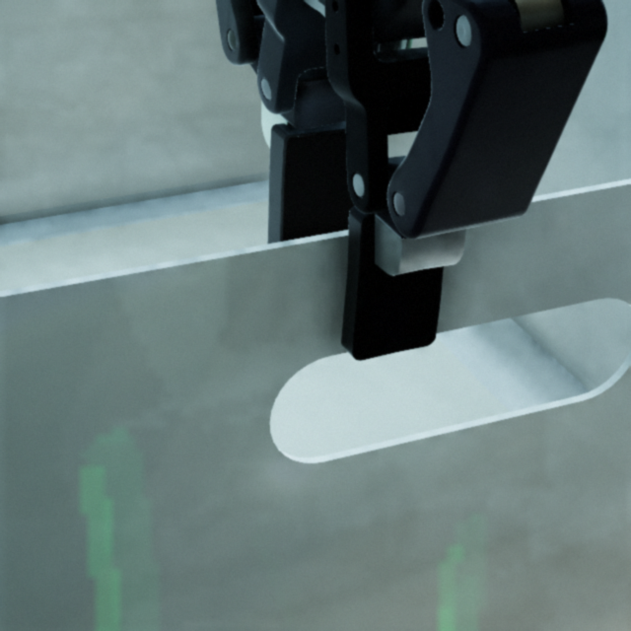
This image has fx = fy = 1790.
If I'm looking through this camera, how far away is the point at (x=254, y=332)? (Unit: centimeters)
40.6 cm
How far is the point at (x=414, y=274) from me, looking through this camera? (Unit: centimeters)
39.9 cm
Distance of the point at (x=214, y=283) from the lens? (Unit: centimeters)
39.6 cm
From this vantage point, how far off is the point at (x=262, y=440)? (Unit: centimeters)
42.2 cm
